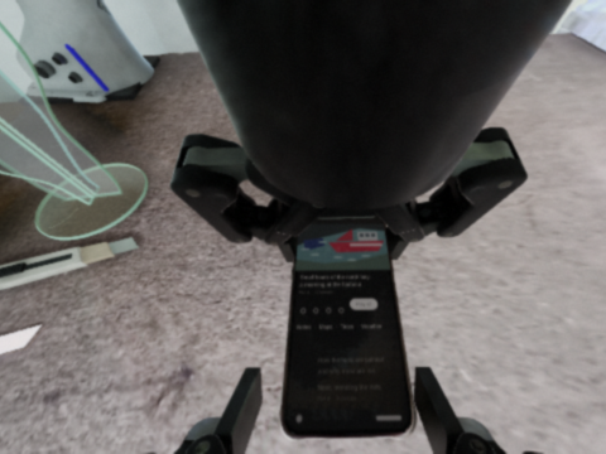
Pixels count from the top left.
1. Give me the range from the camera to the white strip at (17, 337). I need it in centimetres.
approx. 26.8 centimetres
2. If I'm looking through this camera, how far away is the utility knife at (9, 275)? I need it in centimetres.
approx. 29.9 centimetres
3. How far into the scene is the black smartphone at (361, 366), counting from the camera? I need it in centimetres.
approx. 13.3 centimetres
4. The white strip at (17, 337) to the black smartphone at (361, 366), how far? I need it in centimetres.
approx. 33.1 centimetres
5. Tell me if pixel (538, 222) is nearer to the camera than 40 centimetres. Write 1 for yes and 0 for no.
1
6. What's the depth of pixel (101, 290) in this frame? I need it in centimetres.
approx. 28.6 centimetres
